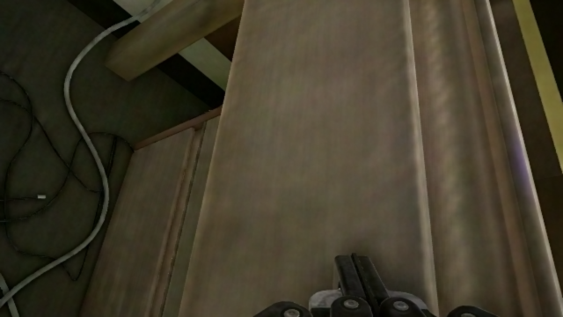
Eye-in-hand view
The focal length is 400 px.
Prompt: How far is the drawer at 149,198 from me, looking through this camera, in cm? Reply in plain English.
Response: About 72.5 centimetres.

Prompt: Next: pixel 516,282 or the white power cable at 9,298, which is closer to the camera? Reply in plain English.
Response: Pixel 516,282.

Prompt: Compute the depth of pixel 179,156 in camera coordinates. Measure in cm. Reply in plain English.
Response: 72.7 centimetres or so.

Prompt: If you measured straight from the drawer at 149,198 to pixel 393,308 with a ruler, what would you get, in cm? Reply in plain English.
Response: Roughly 66.8 centimetres.

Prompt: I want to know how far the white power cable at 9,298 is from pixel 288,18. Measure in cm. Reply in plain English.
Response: ~60.9 centimetres

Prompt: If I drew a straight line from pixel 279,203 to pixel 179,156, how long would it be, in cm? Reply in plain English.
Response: It comes to 53.9 centimetres.

